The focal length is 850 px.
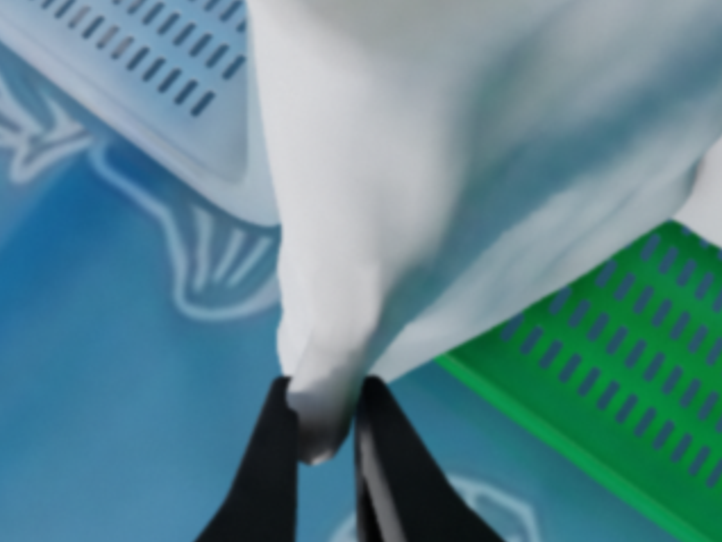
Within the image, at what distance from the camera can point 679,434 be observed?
267 millimetres

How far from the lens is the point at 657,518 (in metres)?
0.27

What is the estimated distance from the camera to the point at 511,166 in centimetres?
12.4

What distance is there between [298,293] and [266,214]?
14.0 centimetres

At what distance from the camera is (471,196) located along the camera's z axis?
0.11 metres

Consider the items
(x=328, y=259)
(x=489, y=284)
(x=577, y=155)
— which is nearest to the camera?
(x=328, y=259)

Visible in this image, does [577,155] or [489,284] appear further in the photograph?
[489,284]

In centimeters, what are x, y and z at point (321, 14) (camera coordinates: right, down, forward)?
(-0.3, -2.3, 7.5)

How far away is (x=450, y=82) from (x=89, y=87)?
0.723ft

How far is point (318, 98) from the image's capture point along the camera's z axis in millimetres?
84

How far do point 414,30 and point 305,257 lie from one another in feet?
0.12

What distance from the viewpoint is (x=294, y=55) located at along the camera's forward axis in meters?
0.08

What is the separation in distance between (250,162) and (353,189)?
0.14 metres

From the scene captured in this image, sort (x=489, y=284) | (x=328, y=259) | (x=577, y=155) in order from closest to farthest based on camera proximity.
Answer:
(x=328, y=259)
(x=577, y=155)
(x=489, y=284)

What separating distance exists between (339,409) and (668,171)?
12.7 centimetres

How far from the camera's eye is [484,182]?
0.11 metres

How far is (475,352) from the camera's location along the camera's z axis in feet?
0.90

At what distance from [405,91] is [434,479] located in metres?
0.04

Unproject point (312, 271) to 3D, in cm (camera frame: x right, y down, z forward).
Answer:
(-0.6, 0.0, 10.7)

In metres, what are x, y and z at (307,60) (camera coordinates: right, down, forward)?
(-0.005, -0.020, 0.078)

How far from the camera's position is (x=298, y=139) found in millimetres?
93
